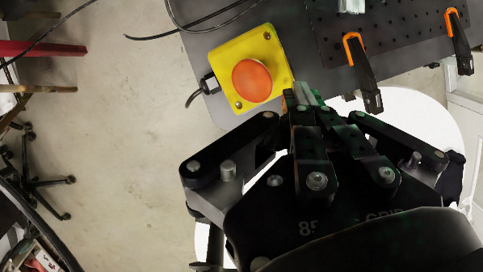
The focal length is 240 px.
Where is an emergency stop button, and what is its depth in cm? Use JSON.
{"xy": [248, 81], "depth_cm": 19.9}
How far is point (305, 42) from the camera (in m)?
0.289
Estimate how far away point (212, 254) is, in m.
0.388
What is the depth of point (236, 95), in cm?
24.7
